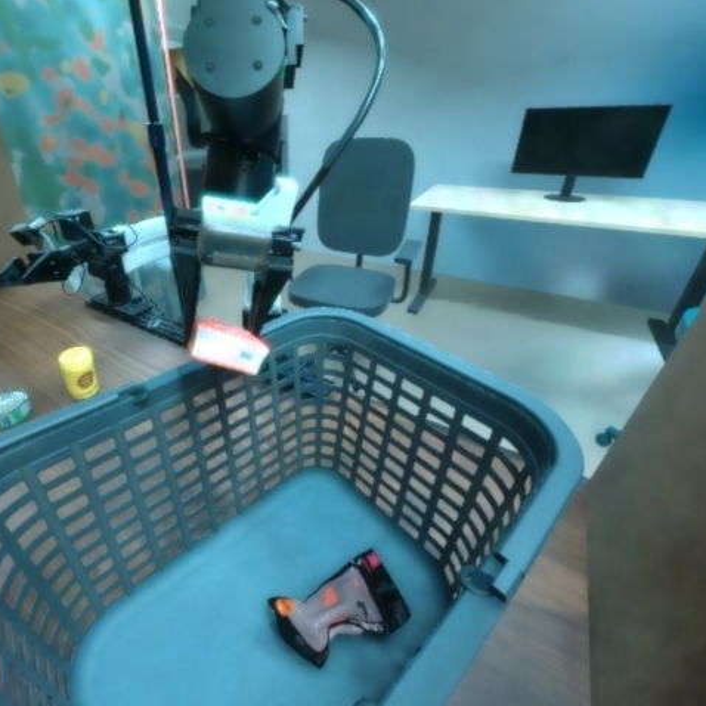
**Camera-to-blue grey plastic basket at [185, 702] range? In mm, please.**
About 364 mm

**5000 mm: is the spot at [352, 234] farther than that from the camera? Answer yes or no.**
No

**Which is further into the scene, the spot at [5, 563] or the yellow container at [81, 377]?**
The yellow container at [81, 377]

